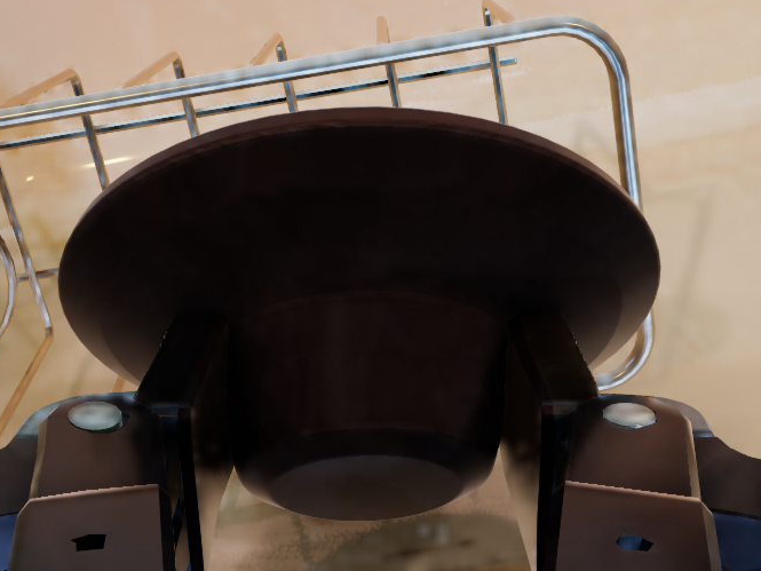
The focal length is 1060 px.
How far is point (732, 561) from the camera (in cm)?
9.7
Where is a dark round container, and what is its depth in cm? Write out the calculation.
Pixel: (326, 299)
Edge pixels: (226, 404), (506, 124)
Apparent size = sqrt((506 - 226)^2 + (404 - 124)^2) = 396 px
Real size ≈ 5.0 cm
Depth = focal length * real size / apparent size = 1060 * 5.0 / 396 = 13.4 cm
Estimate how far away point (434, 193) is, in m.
0.123
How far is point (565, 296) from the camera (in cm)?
14.0
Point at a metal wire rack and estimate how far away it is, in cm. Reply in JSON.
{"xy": [414, 47], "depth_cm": 17.3}
